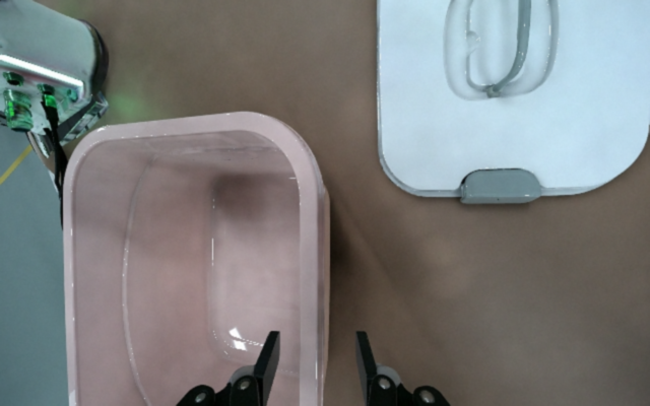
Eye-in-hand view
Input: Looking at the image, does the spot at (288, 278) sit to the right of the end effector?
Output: no
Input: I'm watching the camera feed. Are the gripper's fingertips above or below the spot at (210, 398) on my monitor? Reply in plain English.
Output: In the picture, the gripper's fingertips are above the spot at (210, 398).
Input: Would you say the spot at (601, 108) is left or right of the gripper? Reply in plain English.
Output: Right, no doubt.
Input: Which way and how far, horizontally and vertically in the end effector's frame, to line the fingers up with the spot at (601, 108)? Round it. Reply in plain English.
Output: It's 27 cm right and 19 cm up.
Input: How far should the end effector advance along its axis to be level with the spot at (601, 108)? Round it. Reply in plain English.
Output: The spot at (601, 108) is 5 cm ahead.
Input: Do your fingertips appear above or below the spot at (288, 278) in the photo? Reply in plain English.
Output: In the photo, the fingertips are below the spot at (288, 278).
